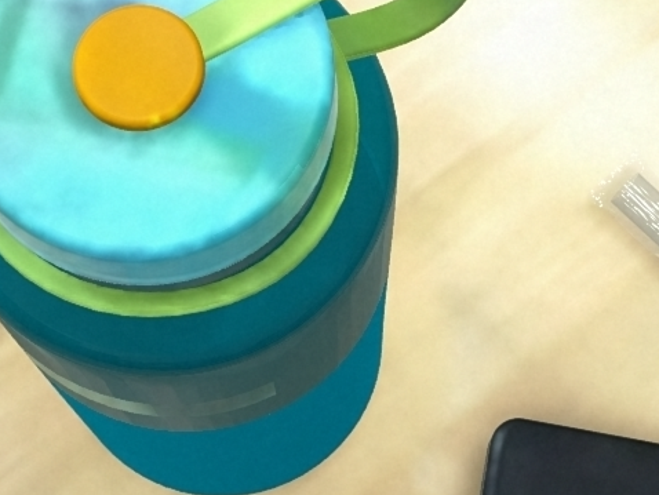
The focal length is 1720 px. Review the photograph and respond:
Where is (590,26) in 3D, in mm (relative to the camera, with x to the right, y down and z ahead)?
(80, -67, 529)

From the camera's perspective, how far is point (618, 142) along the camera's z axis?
51.8cm

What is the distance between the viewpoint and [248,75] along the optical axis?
0.979 feet

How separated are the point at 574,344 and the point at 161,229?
0.767ft

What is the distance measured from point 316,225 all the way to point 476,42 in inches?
8.80

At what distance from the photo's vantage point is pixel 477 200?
0.51 metres

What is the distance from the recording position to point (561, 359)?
499mm

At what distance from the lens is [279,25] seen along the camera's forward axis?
301mm

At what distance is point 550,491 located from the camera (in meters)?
0.47

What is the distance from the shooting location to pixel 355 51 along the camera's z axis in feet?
1.09

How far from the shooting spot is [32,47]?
0.30 meters

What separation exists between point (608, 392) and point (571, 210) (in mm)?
56

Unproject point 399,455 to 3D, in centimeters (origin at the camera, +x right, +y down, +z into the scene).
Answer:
(2.0, 6.0, 49.2)

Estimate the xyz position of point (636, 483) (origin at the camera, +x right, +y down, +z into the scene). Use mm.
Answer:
(84, 65, 473)

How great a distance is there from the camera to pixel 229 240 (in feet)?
0.96

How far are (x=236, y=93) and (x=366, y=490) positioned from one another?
216 millimetres

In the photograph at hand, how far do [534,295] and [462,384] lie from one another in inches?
1.34
